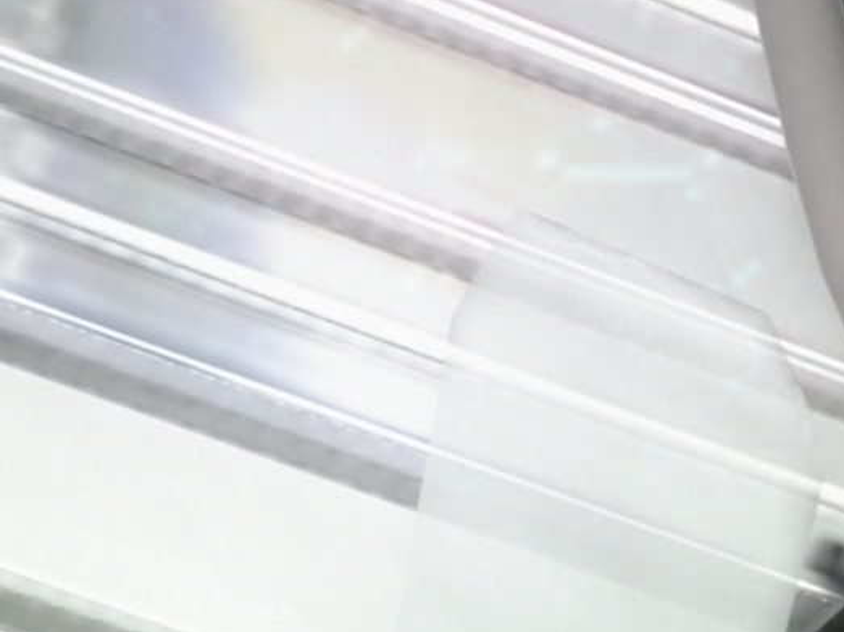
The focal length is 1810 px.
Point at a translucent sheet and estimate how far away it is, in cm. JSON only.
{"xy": [609, 403], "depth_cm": 31.3}
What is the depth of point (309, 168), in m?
0.321
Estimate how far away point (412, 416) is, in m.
0.316
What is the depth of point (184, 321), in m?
0.312
